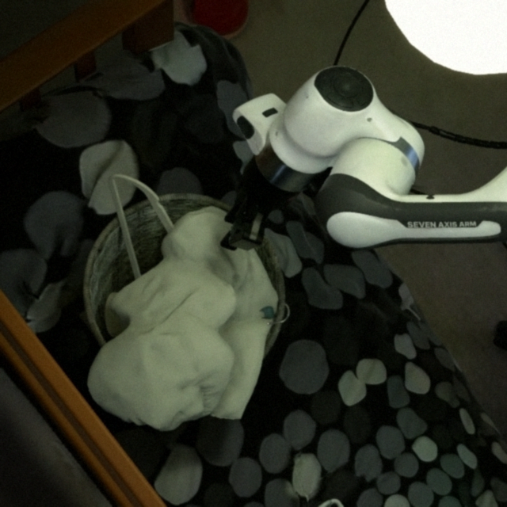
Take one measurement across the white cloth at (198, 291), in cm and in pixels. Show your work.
Actual span: about 30.8 cm
Edges: (157, 429), (223, 210)
Span in the image = sqrt((223 - 157)^2 + (429 - 210)^2) = 229 px
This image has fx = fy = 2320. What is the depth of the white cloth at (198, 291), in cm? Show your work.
Depth = focal length * actual span / span in the image = 2320 * 30.8 / 229 = 312.0 cm
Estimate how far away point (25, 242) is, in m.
3.371
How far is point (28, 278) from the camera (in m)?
3.371
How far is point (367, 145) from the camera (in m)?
2.758
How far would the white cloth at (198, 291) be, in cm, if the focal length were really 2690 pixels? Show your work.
Depth = focal length * actual span / span in the image = 2690 * 30.8 / 229 = 361.8 cm
